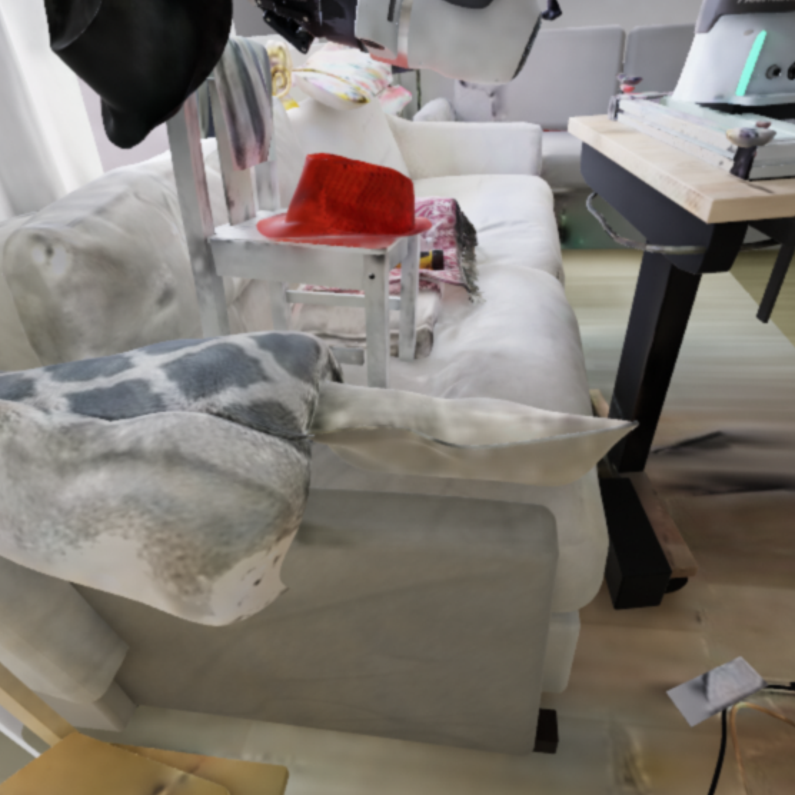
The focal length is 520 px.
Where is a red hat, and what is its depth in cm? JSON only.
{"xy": [321, 195], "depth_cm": 70.0}
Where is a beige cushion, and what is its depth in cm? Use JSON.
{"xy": [565, 456], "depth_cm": 44.6}
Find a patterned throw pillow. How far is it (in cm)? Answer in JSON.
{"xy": [143, 472], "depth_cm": 39.2}
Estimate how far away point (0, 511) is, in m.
0.40
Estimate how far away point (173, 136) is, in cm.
66.7
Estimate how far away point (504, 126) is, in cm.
205.1
